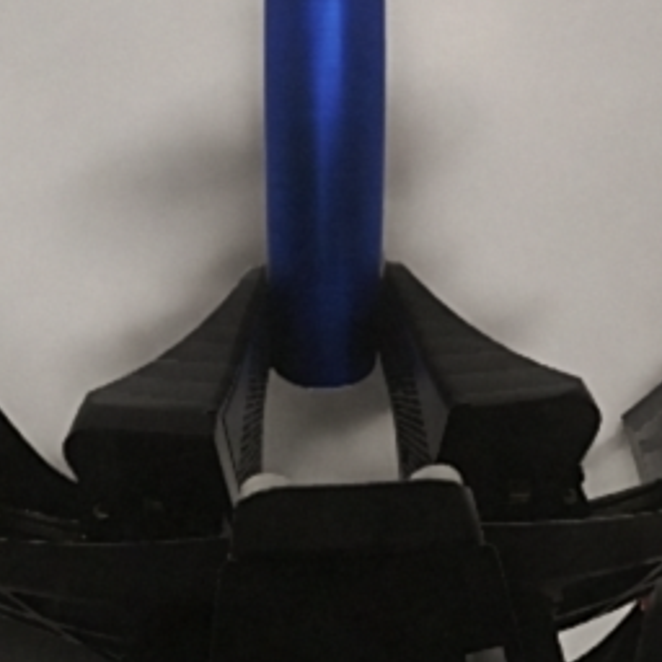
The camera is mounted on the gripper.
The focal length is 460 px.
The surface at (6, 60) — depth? 102 millimetres
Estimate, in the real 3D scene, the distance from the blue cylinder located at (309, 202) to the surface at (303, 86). 24 millimetres
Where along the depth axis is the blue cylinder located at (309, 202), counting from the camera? 91 millimetres
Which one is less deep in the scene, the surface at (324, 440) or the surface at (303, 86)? the surface at (303, 86)
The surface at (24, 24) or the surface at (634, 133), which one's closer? the surface at (24, 24)
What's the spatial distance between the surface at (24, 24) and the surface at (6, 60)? 13 millimetres
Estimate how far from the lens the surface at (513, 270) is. 146 millimetres
